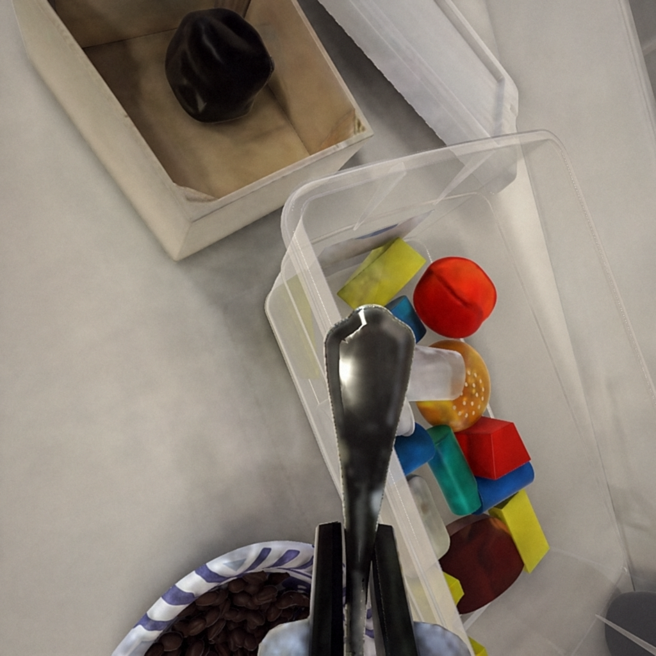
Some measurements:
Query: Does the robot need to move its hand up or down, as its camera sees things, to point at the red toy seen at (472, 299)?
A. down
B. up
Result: B
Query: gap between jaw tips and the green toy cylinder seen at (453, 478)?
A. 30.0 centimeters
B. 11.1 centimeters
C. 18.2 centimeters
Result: C
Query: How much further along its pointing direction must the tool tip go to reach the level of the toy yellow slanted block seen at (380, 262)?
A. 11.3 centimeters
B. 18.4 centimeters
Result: B
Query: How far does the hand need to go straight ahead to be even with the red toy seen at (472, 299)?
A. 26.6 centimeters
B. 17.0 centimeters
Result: B
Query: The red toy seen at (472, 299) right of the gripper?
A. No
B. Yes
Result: B
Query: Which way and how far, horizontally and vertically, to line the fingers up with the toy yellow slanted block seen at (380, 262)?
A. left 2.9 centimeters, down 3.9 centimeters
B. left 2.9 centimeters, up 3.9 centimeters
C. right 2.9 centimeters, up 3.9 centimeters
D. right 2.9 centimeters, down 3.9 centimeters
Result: C
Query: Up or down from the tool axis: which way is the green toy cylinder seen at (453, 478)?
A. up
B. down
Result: B
